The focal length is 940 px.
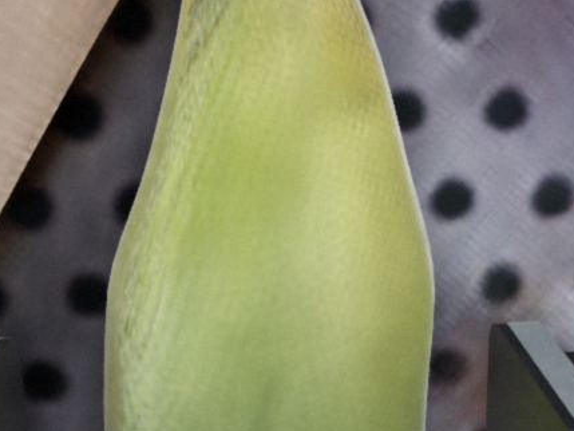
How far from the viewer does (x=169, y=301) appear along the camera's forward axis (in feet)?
0.366

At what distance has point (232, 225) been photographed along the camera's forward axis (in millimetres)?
110

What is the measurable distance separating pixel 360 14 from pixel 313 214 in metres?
0.025

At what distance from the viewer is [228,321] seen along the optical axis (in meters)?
0.109

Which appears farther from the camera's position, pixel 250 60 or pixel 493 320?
pixel 493 320

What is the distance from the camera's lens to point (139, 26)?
0.143 meters

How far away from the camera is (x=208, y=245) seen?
0.362 ft

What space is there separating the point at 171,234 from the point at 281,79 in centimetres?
2.3

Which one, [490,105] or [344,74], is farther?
[490,105]

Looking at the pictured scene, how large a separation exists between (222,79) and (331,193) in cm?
1.8

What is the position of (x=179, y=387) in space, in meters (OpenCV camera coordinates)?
(-0.013, 0.020, 0.111)

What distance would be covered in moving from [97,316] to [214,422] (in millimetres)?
49

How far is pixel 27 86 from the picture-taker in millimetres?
137

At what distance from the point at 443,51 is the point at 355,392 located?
0.061m

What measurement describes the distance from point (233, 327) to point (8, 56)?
0.056 metres

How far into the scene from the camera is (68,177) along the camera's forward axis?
0.147 meters

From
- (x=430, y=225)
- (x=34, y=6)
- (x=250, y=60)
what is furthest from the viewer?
(x=430, y=225)

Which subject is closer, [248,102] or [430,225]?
[248,102]

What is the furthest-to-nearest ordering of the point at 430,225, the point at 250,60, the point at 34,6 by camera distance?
the point at 430,225, the point at 34,6, the point at 250,60

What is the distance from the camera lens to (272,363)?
10.8cm

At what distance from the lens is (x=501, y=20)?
0.148 metres

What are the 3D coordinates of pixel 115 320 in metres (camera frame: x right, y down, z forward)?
(-0.022, 0.013, 0.121)

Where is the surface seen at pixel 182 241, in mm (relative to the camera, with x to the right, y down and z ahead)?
(-12, 3, 112)
